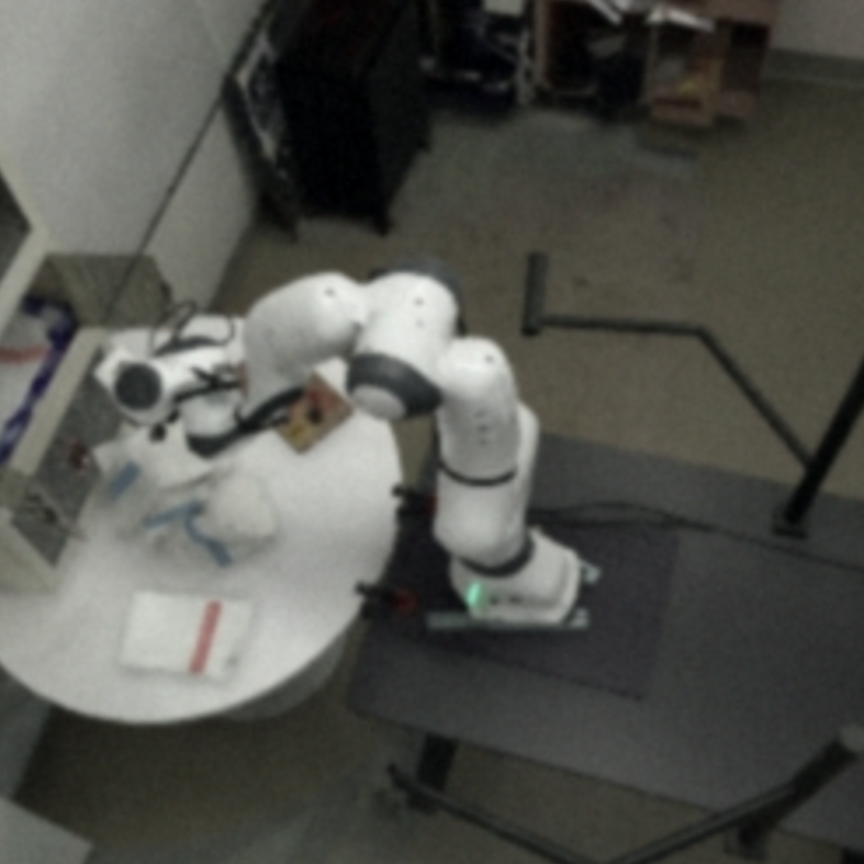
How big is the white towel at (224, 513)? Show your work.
Real size ≈ 20.5 cm
Endpoints: (168, 542), (262, 495)
Size in pixels = √((262 - 168)² + (542 - 495)²) = 105 px
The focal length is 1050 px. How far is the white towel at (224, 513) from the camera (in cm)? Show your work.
Distance = focal length · real size / size in pixels = 1050 · 20.5 / 105 = 205.0 cm
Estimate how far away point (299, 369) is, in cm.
136.1
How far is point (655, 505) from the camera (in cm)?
194.4
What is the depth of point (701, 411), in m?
2.999
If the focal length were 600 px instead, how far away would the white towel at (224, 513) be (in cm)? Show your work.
Distance = focal length · real size / size in pixels = 600 · 20.5 / 105 = 117.1 cm
